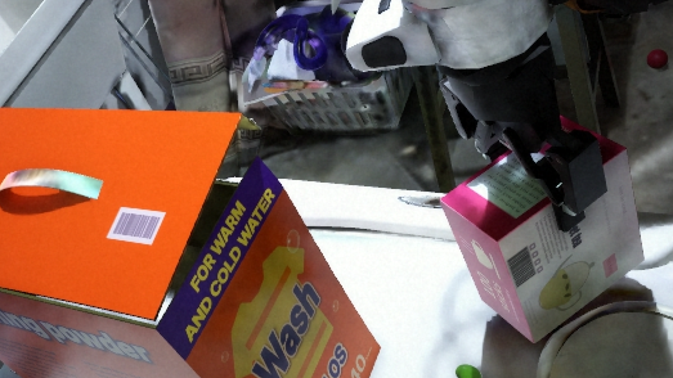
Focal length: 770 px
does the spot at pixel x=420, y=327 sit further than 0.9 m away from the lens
no
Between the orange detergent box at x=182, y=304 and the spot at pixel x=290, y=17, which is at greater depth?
the spot at pixel x=290, y=17
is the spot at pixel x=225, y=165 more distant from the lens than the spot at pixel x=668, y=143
yes
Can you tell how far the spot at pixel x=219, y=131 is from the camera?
0.529 m
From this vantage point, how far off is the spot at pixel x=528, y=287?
0.606 m
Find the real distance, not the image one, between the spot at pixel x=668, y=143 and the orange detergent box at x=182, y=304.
1.747 m
